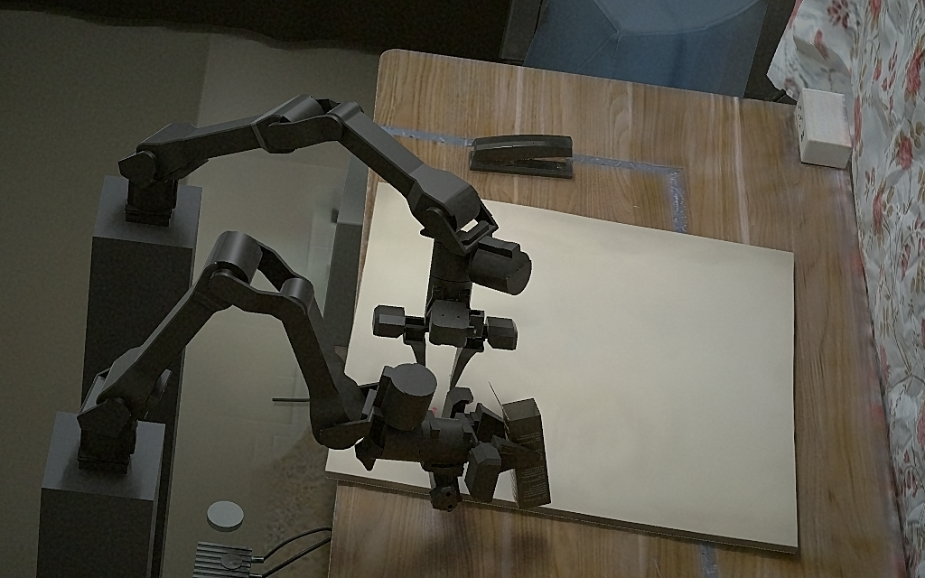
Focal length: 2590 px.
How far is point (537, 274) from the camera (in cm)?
366.5
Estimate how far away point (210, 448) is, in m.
4.566
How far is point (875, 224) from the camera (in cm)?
363.6
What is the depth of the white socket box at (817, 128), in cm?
406.3
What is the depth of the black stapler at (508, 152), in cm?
387.2
